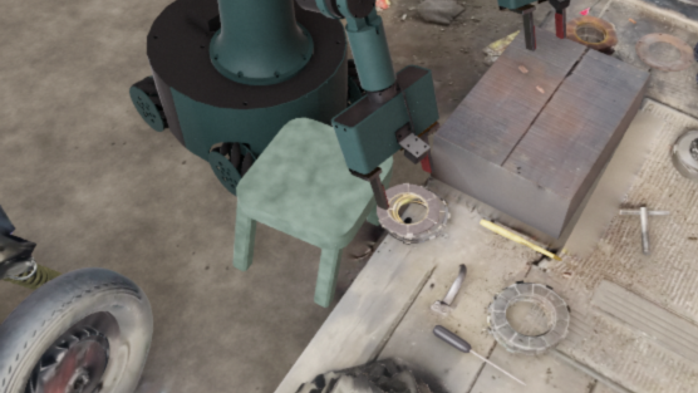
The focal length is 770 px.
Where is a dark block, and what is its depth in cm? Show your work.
Pixel: (588, 93)
Edge pixels: (470, 89), (608, 158)
Size in pixels = √((608 - 470)² + (158 - 89)²) = 154 px
True size ≈ 24.3 cm
Depth = focal length · true size / size in pixels = 770 · 24.3 / 154 = 121.5 cm
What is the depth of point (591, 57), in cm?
128.0
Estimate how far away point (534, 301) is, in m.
1.094
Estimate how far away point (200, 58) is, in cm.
183.9
